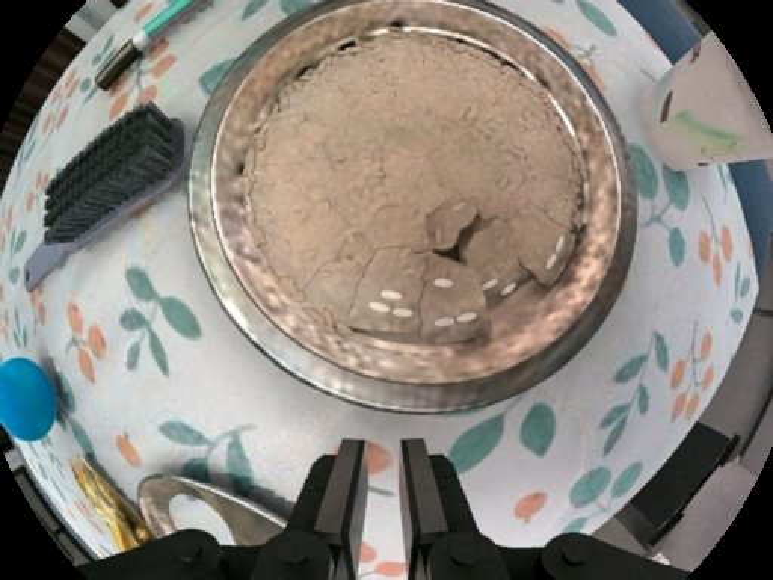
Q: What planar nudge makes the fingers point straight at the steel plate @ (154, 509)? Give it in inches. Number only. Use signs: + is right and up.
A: [-5.9, -3.6]
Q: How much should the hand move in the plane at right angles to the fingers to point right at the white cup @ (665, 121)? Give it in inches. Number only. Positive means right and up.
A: [5.7, 5.5]
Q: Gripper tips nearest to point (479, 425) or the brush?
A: point (479, 425)
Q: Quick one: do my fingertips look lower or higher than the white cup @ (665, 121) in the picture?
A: lower
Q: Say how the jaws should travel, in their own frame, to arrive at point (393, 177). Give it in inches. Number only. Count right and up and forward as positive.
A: [0.1, 3.3, 0.5]
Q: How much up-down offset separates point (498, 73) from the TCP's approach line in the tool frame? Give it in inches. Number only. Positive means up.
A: 5.0
